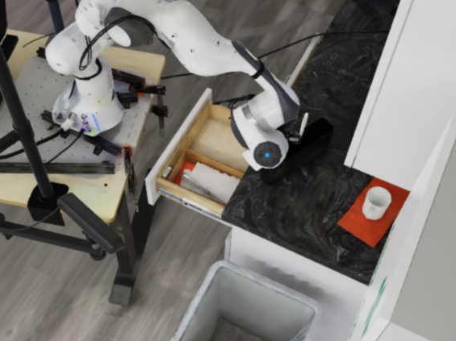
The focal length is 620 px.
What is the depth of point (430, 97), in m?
1.176
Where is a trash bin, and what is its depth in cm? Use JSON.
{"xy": [227, 318], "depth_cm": 231.7}
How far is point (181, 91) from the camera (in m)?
3.268
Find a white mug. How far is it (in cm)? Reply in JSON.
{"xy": [374, 196], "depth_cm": 190.0}
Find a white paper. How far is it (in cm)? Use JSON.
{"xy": [209, 182], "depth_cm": 211.6}
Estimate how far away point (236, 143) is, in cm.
222.3
